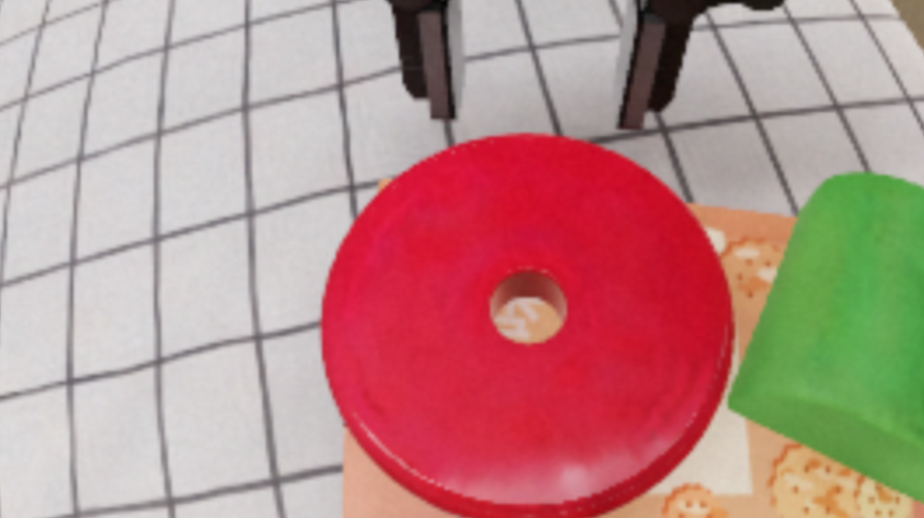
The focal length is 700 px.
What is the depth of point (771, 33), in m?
0.269
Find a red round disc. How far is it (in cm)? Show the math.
Location: (607, 390)
Edge pixels: (385, 189), (671, 475)
Size in the image = sqrt((671 - 385)^2 + (475 - 189)^2) = 404 px
Physical size ≈ 9.5 cm
Depth = focal length * physical size / size in the image = 700 * 9.5 / 404 = 16.5 cm
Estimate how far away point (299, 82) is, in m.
0.249
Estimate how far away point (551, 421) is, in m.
0.149
